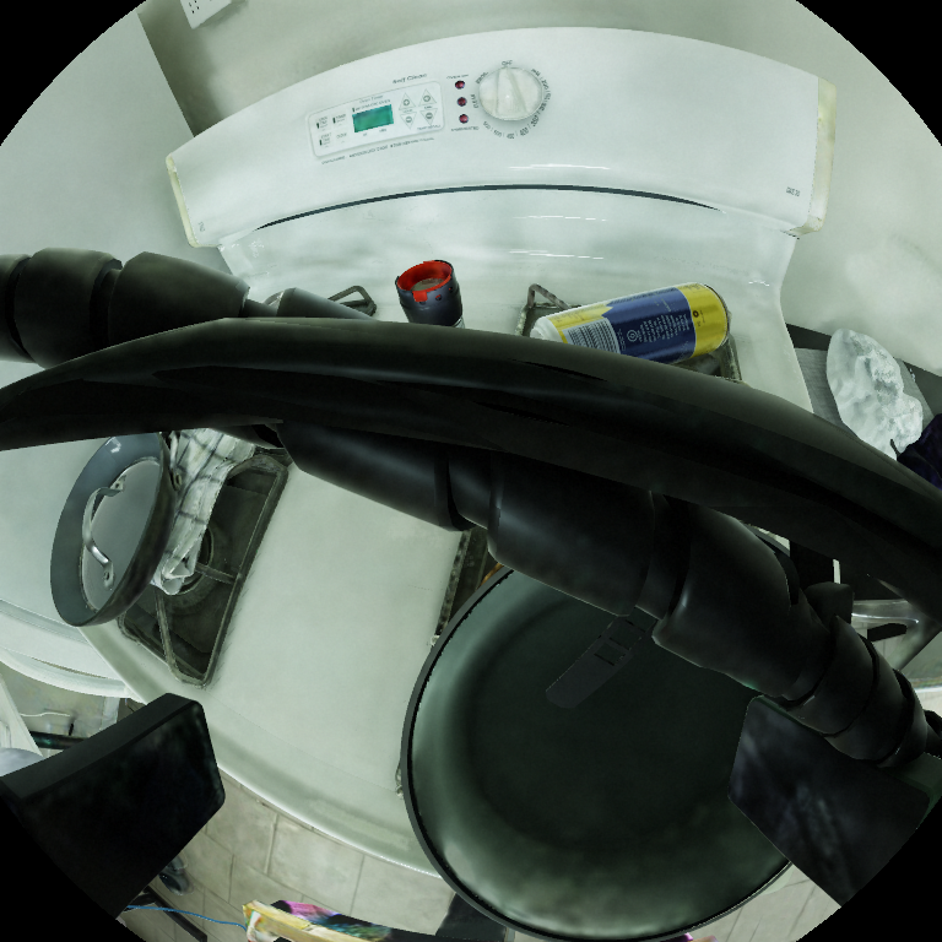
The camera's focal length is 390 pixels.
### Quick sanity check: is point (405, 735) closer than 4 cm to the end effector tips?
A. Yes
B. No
B. No

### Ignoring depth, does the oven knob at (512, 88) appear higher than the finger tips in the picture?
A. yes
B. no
A. yes

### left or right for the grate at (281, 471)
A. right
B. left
B. left

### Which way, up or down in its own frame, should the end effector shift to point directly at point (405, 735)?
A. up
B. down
B. down

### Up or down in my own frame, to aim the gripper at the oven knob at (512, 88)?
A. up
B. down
A. up

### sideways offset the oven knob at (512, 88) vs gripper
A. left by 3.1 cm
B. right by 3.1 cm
B. right by 3.1 cm

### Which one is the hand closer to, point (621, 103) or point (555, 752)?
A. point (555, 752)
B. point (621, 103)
A. point (555, 752)

